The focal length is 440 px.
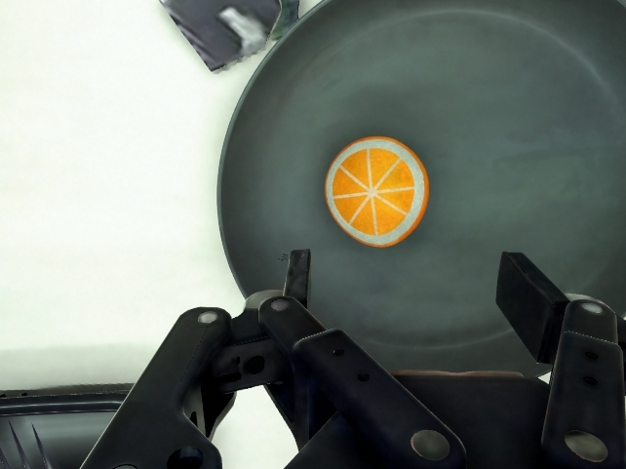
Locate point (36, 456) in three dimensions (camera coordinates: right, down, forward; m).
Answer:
(-0.218, 0.175, 0.356)

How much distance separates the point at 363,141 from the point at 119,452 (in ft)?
0.61

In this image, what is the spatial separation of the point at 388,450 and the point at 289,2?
0.732ft

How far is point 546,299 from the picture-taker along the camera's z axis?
0.422 feet

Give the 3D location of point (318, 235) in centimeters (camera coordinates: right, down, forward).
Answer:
(0.3, 0.0, 27.5)

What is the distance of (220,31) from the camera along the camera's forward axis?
23.2 cm

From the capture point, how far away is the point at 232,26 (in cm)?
23.2

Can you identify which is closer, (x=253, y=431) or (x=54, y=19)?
(x=54, y=19)

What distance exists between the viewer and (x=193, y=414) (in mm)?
97

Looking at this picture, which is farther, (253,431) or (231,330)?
(253,431)

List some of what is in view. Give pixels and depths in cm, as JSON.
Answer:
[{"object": "orange", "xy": [371, 189], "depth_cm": 22.1}]

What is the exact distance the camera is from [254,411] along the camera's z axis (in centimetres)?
33.8

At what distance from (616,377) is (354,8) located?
191 millimetres

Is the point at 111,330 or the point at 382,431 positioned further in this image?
the point at 111,330

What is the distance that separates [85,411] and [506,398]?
0.30 m

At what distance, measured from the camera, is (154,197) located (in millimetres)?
275

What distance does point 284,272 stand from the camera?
0.28 m

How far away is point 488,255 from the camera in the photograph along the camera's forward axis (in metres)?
0.28
